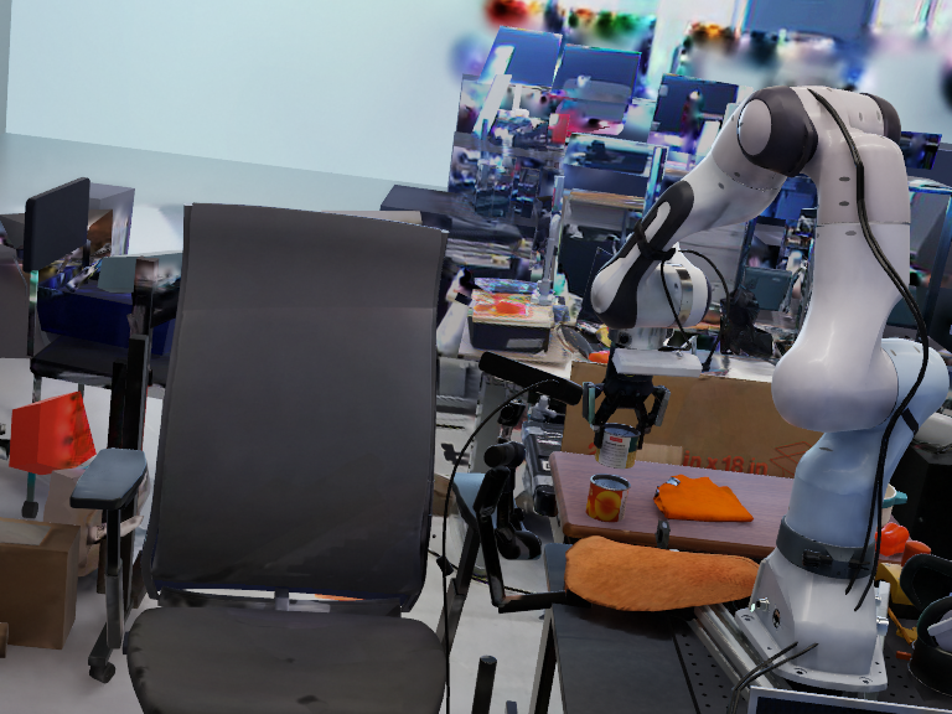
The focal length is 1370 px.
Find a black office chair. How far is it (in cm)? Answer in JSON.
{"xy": [275, 438], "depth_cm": 232.5}
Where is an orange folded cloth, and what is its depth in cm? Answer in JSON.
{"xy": [707, 507], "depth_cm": 227.8}
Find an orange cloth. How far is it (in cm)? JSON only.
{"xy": [612, 563], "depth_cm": 188.0}
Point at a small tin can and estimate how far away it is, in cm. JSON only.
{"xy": [622, 446], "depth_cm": 217.1}
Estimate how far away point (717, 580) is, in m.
1.84
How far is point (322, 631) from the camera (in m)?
2.24
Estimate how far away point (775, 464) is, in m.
2.55
